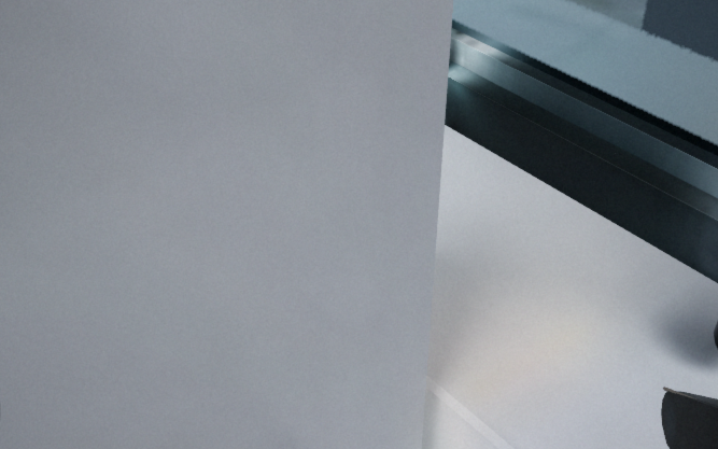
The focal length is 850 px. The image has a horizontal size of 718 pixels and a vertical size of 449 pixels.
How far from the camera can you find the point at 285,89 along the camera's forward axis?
421 mm

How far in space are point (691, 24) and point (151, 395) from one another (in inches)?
23.46

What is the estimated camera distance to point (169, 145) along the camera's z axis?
1.277 ft

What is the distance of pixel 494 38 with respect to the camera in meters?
0.982

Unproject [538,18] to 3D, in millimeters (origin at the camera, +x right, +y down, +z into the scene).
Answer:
(195, -223, 919)

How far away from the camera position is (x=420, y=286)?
60.7 centimetres

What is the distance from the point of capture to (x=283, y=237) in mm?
477

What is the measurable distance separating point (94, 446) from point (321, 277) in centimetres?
16.1

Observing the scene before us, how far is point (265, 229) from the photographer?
0.463m

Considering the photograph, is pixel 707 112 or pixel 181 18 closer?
pixel 181 18

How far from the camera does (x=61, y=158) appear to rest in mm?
354

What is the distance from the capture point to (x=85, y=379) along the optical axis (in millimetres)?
427

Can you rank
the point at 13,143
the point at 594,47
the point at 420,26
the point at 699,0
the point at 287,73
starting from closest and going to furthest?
the point at 13,143 < the point at 287,73 < the point at 420,26 < the point at 699,0 < the point at 594,47

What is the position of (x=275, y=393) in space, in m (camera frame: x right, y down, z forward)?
(-0.054, 0.109, 0.549)

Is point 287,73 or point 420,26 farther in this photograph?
point 420,26

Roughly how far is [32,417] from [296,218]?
0.559 feet

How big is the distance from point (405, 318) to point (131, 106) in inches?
12.08

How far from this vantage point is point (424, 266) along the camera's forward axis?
0.597m

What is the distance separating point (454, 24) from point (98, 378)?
0.716 meters

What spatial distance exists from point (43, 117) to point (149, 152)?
0.055 metres

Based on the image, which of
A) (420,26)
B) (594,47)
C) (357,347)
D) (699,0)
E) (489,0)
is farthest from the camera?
(489,0)

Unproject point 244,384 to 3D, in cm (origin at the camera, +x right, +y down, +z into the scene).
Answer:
(-7.0, 9.9, 52.2)
